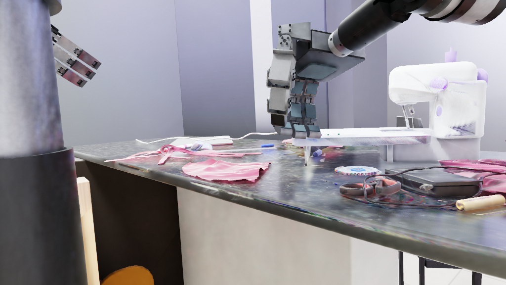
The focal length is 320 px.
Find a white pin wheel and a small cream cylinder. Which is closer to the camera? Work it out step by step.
White pin wheel: pixel (368, 171), depth ≈ 60.3 cm
Small cream cylinder: pixel (497, 199), depth ≈ 38.4 cm
Depths: 38.4 < 60.3
Closer to the camera: small cream cylinder
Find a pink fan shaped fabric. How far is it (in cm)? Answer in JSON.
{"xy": [201, 168], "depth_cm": 72.3}
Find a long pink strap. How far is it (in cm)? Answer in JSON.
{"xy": [180, 149], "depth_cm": 101.0}
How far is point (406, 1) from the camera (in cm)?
36.2
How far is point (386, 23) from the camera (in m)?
0.395
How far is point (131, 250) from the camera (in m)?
1.308
